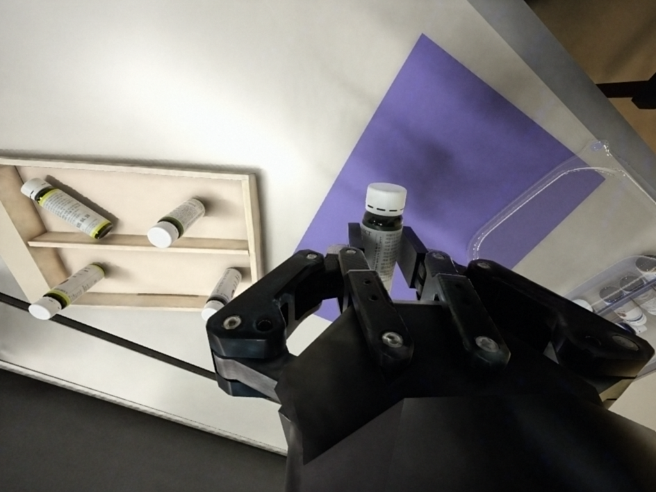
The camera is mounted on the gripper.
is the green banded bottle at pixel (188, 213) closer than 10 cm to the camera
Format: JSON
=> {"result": false}
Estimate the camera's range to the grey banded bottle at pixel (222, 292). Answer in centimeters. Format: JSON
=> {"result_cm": 29.7}
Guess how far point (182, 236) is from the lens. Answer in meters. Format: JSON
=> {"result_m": 0.322}
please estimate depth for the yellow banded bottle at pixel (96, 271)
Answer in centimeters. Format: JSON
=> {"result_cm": 32.9}
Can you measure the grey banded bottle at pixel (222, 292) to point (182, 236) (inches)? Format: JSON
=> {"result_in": 3.5}
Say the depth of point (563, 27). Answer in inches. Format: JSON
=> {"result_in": 31.7}
